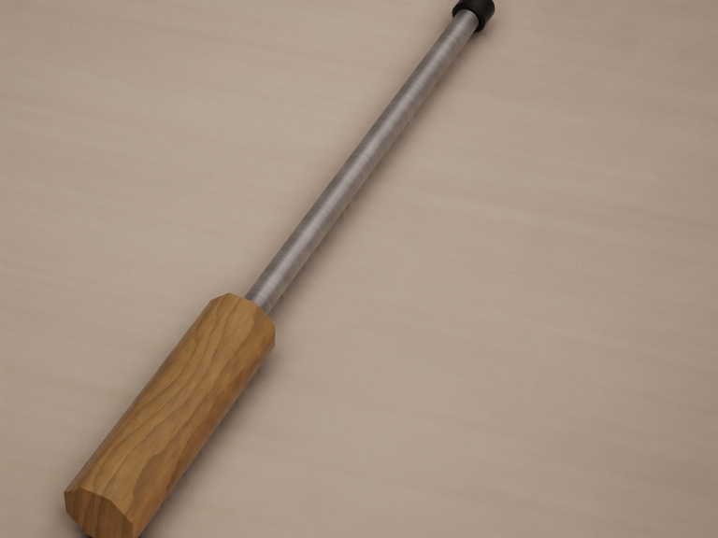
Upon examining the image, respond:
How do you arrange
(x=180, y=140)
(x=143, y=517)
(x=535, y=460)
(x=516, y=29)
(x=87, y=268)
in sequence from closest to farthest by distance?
(x=143, y=517), (x=535, y=460), (x=87, y=268), (x=180, y=140), (x=516, y=29)

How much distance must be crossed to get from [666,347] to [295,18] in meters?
0.178

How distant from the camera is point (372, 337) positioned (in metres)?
0.515

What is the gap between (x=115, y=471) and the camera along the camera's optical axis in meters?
0.455

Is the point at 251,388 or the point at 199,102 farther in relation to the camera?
the point at 199,102

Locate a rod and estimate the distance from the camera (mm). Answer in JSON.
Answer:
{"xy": [213, 369], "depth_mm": 480}

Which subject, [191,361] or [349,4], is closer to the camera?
[191,361]

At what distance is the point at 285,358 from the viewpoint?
50.9cm

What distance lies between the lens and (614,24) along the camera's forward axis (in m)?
0.611

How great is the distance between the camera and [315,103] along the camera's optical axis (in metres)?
0.581

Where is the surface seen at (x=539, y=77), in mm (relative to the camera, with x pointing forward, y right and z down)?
(592, 58, -62)

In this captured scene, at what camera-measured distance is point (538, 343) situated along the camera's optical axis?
515 mm

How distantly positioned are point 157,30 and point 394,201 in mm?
110

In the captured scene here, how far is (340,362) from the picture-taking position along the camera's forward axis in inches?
20.03

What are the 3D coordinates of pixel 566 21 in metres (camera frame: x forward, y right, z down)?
(0.612, 0.069, -0.083)

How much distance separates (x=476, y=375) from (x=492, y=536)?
0.175ft

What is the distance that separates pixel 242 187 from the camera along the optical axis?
0.555m

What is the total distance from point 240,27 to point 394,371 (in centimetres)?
15.5
